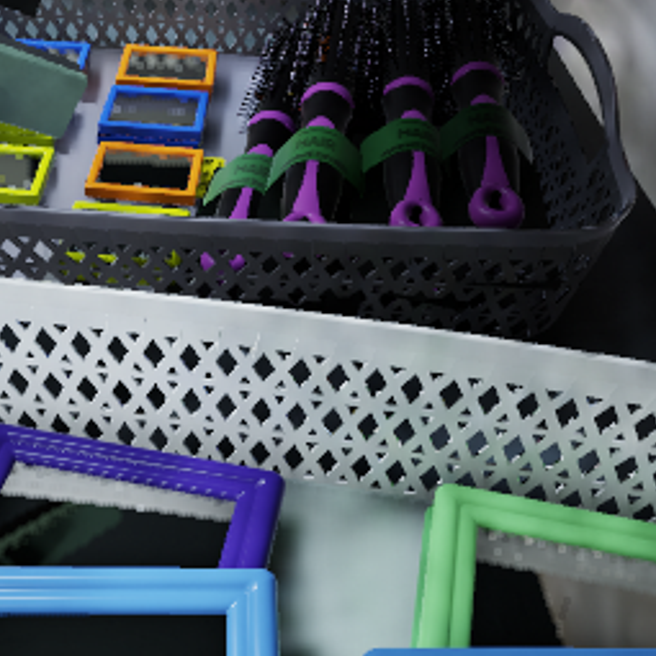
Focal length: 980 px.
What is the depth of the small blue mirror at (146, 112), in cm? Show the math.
True span: about 5.3 cm
Endpoints: (103, 109), (205, 117)
Span in pixels = sqrt((205 - 103)^2 + (117 - 109)^2) = 102 px
Depth = focal length * true span / span in pixels = 980 * 5.3 / 102 = 50.9 cm
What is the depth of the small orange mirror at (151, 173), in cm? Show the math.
True span: about 5.3 cm
Endpoints: (90, 168), (200, 178)
Span in pixels = sqrt((200 - 90)^2 + (178 - 168)^2) = 110 px
Depth = focal length * true span / span in pixels = 980 * 5.3 / 110 = 47.2 cm
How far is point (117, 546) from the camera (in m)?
0.30
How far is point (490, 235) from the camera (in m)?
0.35
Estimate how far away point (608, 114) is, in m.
0.42
